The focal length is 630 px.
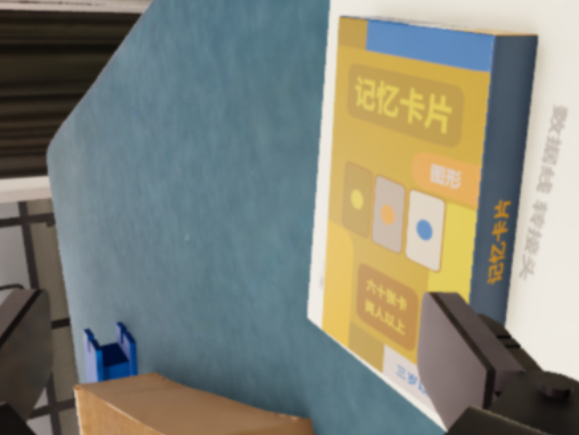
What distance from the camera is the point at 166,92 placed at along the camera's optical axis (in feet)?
2.107

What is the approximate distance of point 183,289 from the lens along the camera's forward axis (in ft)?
2.208

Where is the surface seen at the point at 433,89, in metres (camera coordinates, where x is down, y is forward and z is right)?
(-0.047, 0.238, 0.053)

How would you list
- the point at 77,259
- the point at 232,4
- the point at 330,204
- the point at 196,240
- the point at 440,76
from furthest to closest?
the point at 77,259 → the point at 196,240 → the point at 232,4 → the point at 330,204 → the point at 440,76

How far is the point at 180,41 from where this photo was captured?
0.595 meters

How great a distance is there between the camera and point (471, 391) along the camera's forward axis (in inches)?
4.75

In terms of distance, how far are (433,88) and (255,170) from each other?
0.280m

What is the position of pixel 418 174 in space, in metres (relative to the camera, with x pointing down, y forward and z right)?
(-0.017, 0.251, 0.049)

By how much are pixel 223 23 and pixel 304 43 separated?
0.121 metres

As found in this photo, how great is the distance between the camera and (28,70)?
133.4cm

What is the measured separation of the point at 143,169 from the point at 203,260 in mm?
175

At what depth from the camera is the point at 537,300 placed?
0.240 m

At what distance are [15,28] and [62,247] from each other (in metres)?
0.487

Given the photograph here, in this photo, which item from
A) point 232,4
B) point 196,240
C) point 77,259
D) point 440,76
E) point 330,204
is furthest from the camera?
point 77,259

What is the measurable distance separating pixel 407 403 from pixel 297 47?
9.40 inches

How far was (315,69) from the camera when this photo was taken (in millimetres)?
418

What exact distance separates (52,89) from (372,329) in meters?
1.280

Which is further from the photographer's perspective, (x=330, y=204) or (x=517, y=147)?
(x=330, y=204)

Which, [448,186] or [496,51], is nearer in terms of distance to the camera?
[496,51]

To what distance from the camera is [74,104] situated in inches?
56.17

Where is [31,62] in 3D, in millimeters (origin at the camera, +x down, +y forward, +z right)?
(-338, 1329, -565)

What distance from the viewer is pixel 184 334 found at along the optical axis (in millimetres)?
687
